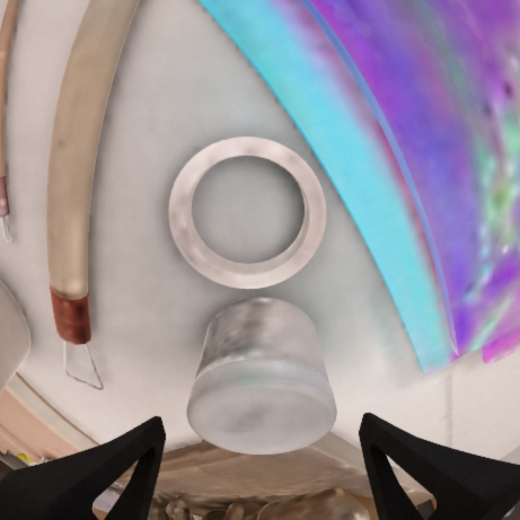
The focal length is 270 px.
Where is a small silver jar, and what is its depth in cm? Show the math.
Pixel: (246, 320)
Edges: (205, 339), (318, 339)
Size in pixels = 318 − 205 = 113 px
Physical size ≈ 5.1 cm
Depth = focal length × physical size / size in pixels = 270 × 5.1 / 113 = 12.2 cm
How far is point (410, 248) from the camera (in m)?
0.118
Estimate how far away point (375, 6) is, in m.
0.069
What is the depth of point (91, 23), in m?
0.065
